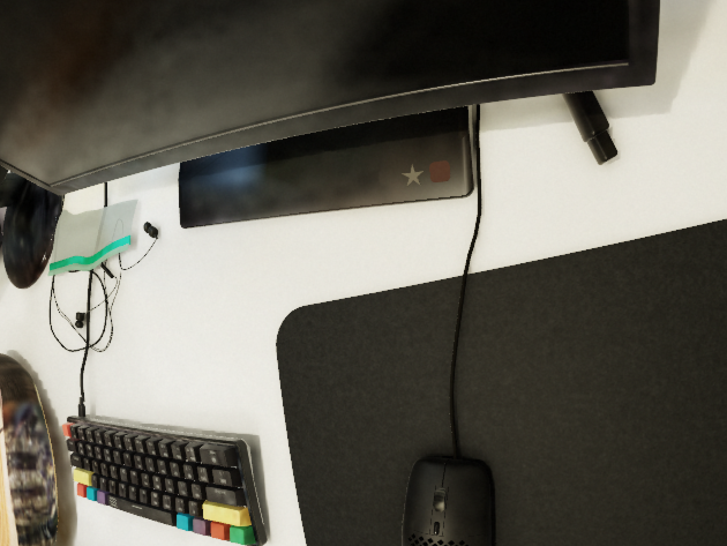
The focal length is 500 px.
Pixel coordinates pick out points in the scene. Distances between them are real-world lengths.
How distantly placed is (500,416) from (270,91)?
0.268m

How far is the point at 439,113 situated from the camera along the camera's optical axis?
1.218 ft

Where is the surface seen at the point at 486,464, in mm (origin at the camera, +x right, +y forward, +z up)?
(86, 336, -140)

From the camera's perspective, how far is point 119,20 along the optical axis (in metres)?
0.228

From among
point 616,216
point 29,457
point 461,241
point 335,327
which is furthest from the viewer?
point 29,457

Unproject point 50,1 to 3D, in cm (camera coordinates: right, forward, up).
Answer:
(-17.8, 21.0, 14.3)

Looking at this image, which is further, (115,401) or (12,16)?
(115,401)

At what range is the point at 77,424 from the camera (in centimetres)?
51.6

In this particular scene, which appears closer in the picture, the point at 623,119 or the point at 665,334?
the point at 665,334

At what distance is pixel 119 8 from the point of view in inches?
8.64

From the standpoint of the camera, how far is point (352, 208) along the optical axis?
0.406 m

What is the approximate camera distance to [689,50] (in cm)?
29.8

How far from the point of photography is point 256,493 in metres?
0.425

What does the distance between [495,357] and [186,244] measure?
1.078 ft

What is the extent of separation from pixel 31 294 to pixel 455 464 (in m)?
0.660

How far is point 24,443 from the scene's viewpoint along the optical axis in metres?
0.520

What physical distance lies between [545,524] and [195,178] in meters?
0.441
